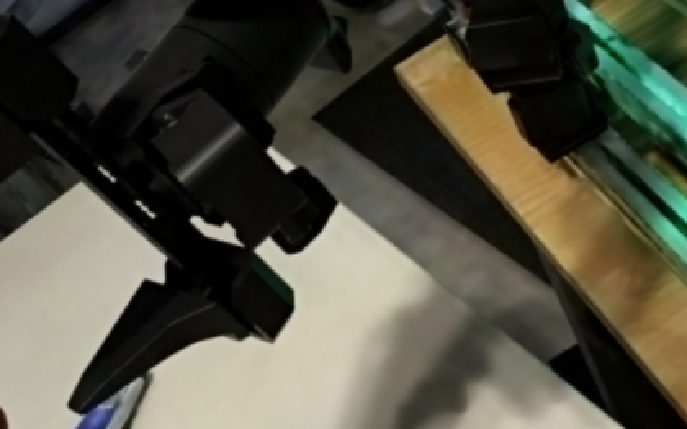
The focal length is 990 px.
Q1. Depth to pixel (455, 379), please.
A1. approx. 0.61 m

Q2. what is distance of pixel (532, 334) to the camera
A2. approx. 1.72 m

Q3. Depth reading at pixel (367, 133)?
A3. approx. 2.32 m

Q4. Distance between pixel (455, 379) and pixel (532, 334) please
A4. approx. 1.15 m

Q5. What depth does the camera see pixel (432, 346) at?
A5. approx. 0.64 m

